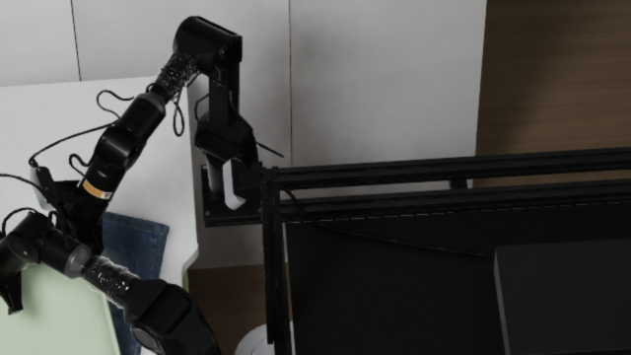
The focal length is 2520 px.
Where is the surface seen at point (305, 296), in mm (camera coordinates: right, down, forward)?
(-18, 208, 4415)

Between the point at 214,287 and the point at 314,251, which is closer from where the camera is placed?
the point at 314,251

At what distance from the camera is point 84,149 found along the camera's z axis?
15.226 feet

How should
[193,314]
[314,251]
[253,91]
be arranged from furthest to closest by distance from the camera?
[253,91] → [314,251] → [193,314]

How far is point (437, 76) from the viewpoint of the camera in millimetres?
5019

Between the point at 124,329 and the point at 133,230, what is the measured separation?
21.5 cm

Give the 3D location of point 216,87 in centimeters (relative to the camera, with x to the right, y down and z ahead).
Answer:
(-16.8, -15.3, 428.6)

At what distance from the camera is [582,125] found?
5.560m

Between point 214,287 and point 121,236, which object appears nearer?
point 121,236

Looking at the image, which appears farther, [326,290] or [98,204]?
[326,290]

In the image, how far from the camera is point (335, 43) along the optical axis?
4.836 m

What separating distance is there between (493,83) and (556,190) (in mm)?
1134

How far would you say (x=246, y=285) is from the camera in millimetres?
5306

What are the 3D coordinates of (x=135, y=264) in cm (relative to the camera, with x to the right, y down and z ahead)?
(-31.9, 15.5, 447.6)

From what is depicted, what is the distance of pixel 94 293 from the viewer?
4224 millimetres

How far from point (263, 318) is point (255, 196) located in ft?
4.157

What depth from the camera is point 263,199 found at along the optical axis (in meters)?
4.031

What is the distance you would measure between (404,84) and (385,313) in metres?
0.744

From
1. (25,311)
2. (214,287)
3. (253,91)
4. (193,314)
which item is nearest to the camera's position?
(193,314)

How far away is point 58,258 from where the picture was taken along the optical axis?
3.902m

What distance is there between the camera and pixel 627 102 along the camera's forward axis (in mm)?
5600

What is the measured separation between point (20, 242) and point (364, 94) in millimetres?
1232

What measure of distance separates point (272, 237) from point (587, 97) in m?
1.657
